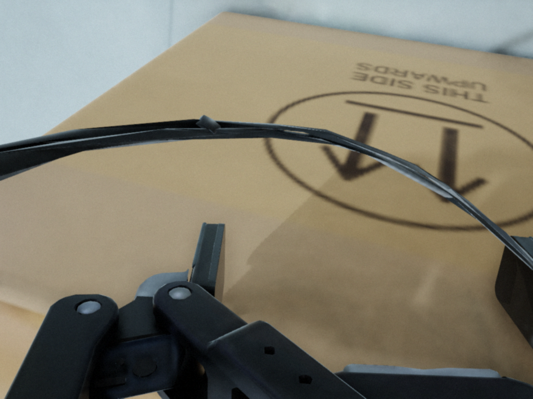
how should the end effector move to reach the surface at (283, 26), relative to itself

Left: 0.7 in, up: 1.9 in, forward: 10.0 in

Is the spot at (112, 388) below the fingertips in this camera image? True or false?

True

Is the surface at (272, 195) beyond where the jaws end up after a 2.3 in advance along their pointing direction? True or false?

False

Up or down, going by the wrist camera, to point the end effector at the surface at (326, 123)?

Up

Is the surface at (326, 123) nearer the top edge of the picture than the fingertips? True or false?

True

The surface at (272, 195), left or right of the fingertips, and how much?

Left: 1.1 in

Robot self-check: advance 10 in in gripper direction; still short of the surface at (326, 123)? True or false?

False

